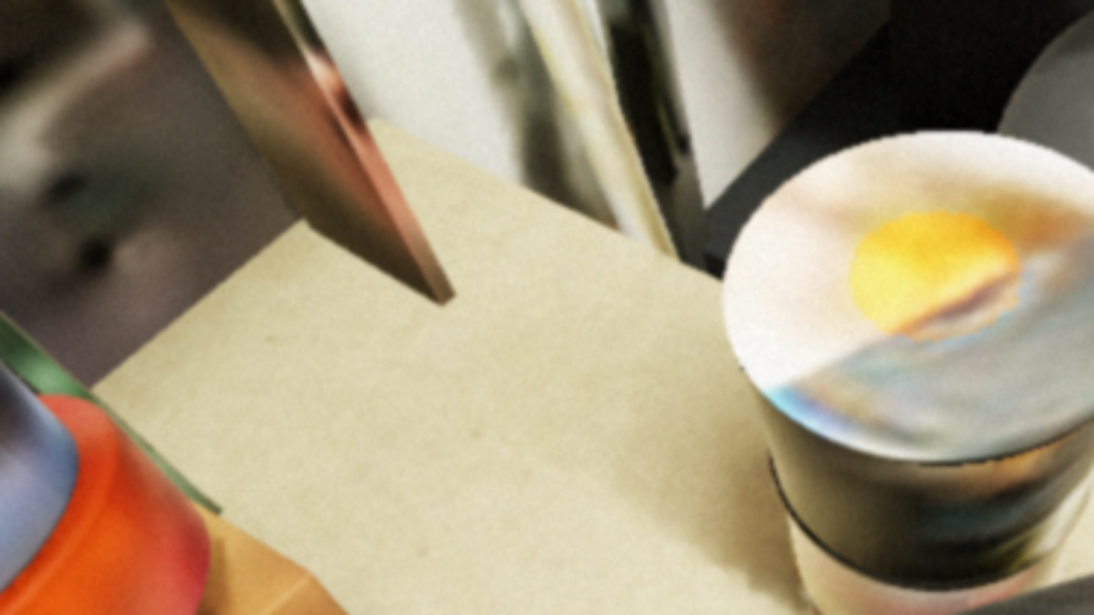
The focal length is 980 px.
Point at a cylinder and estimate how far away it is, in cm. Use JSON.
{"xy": [888, 383], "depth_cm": 20.4}
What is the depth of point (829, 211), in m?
0.240
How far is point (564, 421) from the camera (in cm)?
38.0
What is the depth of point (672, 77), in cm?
74.2
